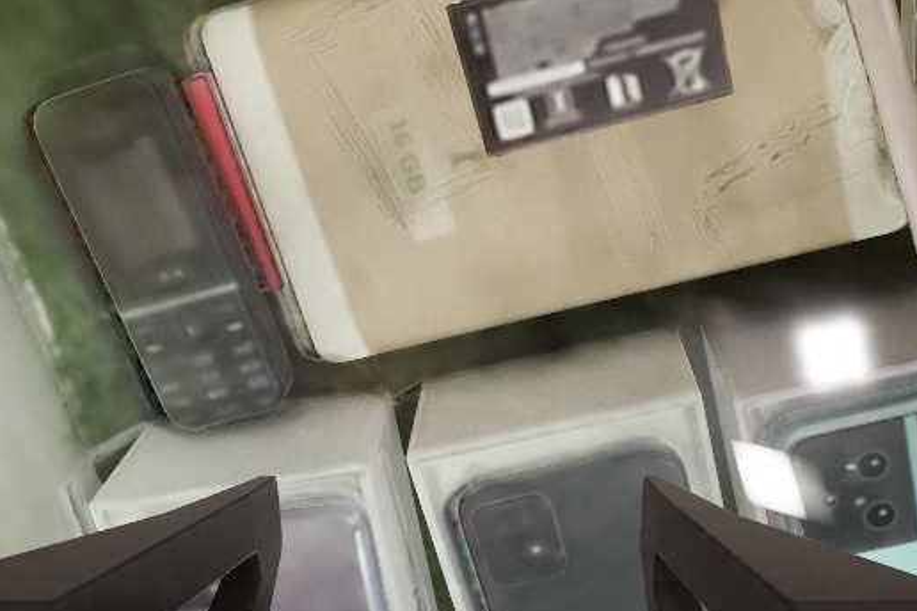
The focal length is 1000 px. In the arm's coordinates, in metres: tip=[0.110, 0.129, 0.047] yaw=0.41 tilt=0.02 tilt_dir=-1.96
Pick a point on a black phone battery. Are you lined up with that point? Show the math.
Black phone battery: at (603, 59)
Where the gripper would land: (478, 348)
Error right in the picture ≈ 0.027 m
Error up in the picture ≈ 0.068 m
Picture right, in the arm's axes = (cos(yaw), sin(yaw)) = (cos(0.41), sin(0.41)) = (0.917, 0.399)
Picture up, in the arm's axes = (-sin(yaw), cos(yaw)) = (-0.399, 0.917)
Move = error right × picture right + error up × picture up = 0.027 × (0.917, 0.399) + 0.068 × (-0.399, 0.917) = (-0.002, 0.073) m
Target = tip + move = (0.110, 0.129) + (-0.002, 0.073) = (0.108, 0.202) m
Length of the move = √((-0.002)² + 0.073²) = 0.073 m
Lined up (within 0.02 m)? 0.073 ≥ 0.02, so no
